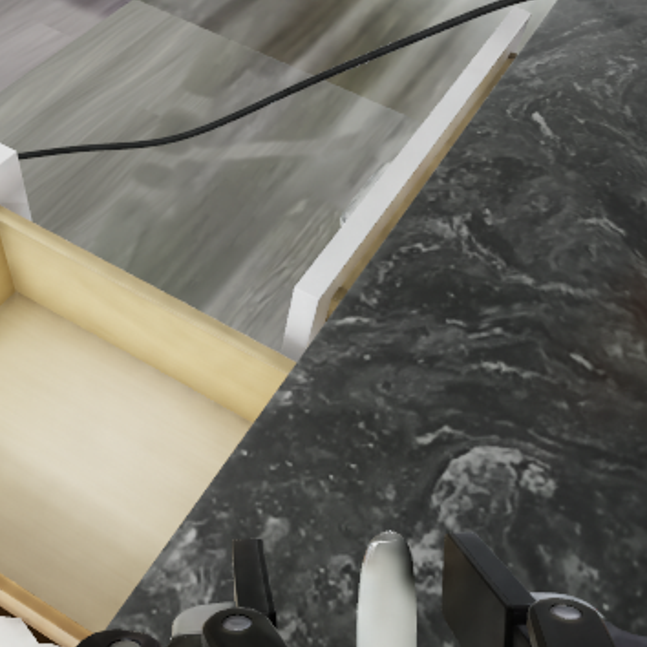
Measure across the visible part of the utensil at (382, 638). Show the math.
Real size: about 1.4 cm
Endpoints: (356, 638), (416, 638)
Size in pixels = 416 - 356 = 60 px
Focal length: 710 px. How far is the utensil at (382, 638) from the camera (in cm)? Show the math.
Distance = focal length * real size / size in pixels = 710 * 1.4 / 60 = 16.6 cm
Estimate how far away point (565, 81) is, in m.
0.532
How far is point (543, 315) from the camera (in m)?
0.402
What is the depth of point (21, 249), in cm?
51.8
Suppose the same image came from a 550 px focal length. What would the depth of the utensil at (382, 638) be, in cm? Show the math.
Distance = focal length * real size / size in pixels = 550 * 1.4 / 60 = 12.8 cm
